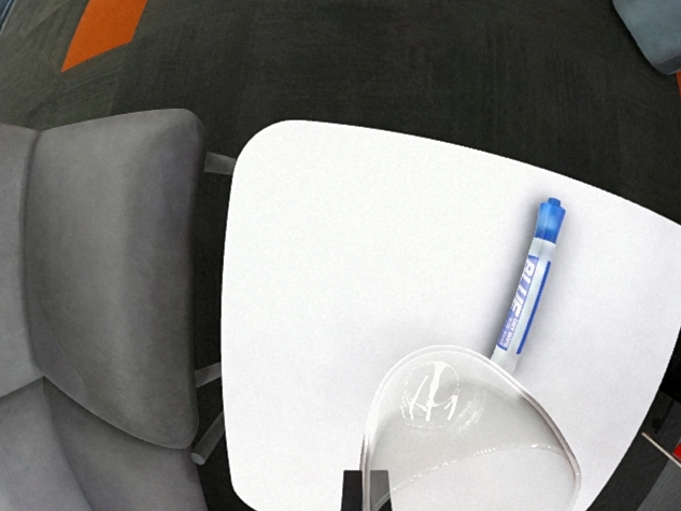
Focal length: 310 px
Between the spot at pixel <343, 316> and the blue marker located at <541, 260>, the distance is 13 cm.
The distance from the spot at pixel <288, 251> to the spot at pixel <417, 110> is 73 cm.
Seen from the camera, of the blue marker located at <541, 260> and the spot at pixel <183, 79> the further one is the spot at pixel <183, 79>.
For the spot at pixel <343, 316> versus the spot at pixel <243, 27>, the deeper object is the spot at pixel <243, 27>.
